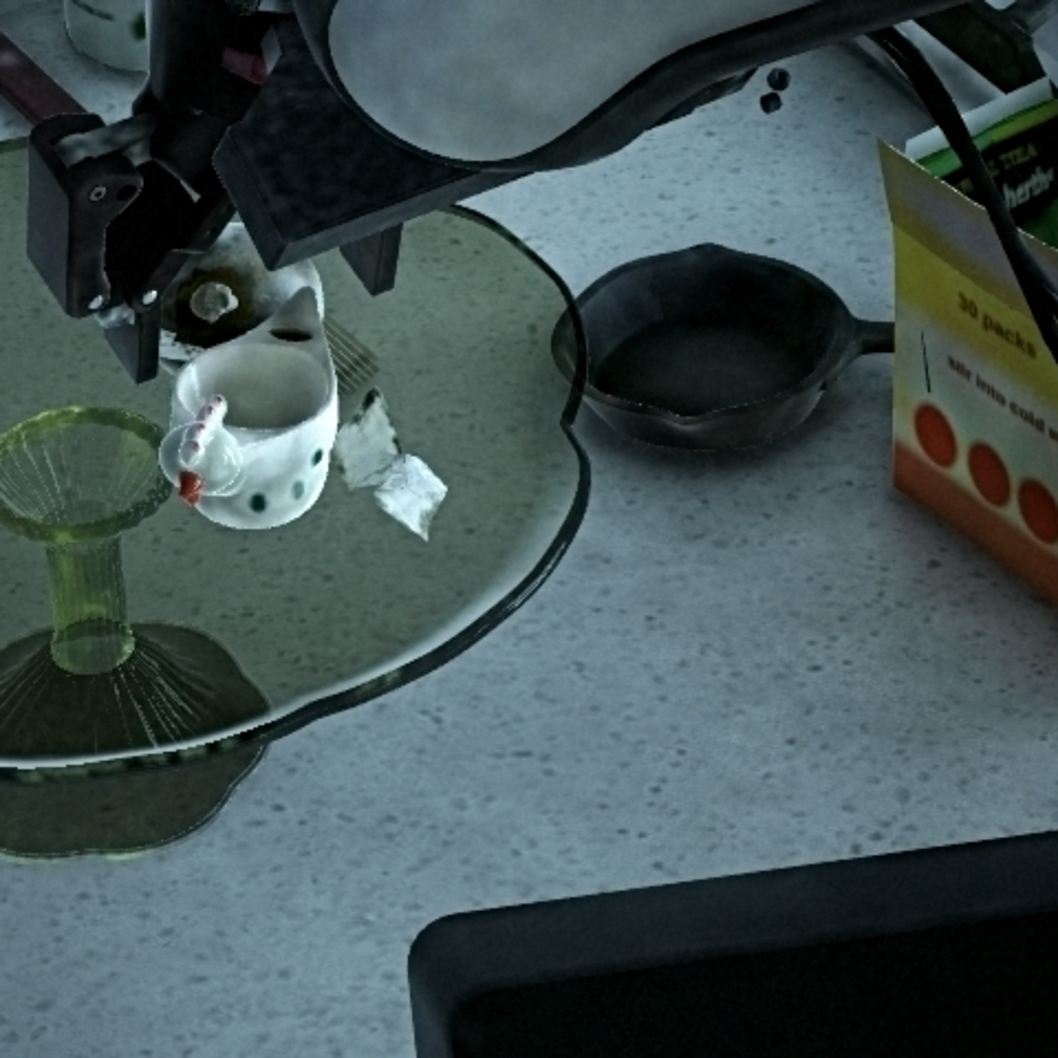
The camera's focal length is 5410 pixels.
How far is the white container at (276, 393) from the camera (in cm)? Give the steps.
Physical size ≈ 5.9 cm
Opposite edges: (247, 333), (247, 528)
Size in pixels = 528 − 333 = 195 px
Distance from the camera = focal length × physical size ÷ size in pixels = 5410 × 5.9 ÷ 195 = 163.7 cm
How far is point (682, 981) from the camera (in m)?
0.790
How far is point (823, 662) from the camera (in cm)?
166.4
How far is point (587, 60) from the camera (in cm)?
127.5
